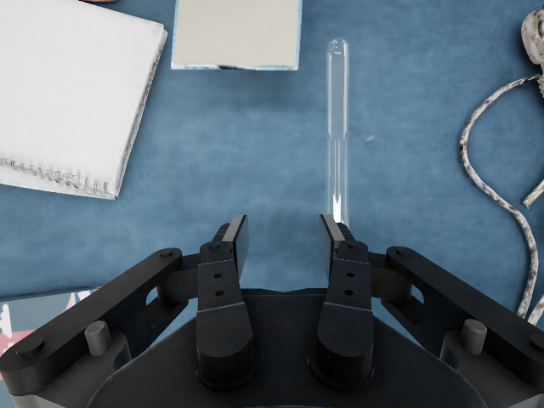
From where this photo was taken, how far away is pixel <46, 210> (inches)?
Maybe 9.7 inches.
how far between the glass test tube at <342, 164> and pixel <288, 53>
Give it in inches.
I get 3.8 inches.
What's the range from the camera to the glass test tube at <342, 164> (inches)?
Its depth is about 8.5 inches.
